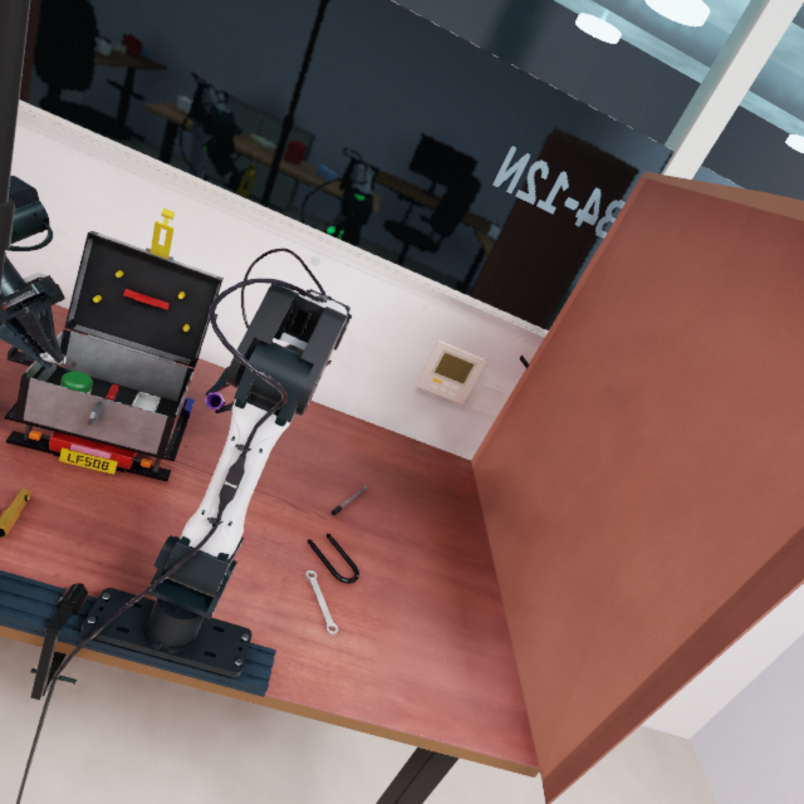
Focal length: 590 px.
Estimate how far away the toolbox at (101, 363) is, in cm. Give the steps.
True size ≈ 33.4 cm
Endpoints: (81, 437), (135, 246)
Size in the image = √((135 - 81)² + (437 - 246)²) = 198 px
Distance from the camera = focal length · true size / size in the image = 590 · 33.4 / 198 = 99.5 cm
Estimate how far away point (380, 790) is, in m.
1.507
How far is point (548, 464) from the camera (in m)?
1.155
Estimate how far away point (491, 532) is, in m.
1.283
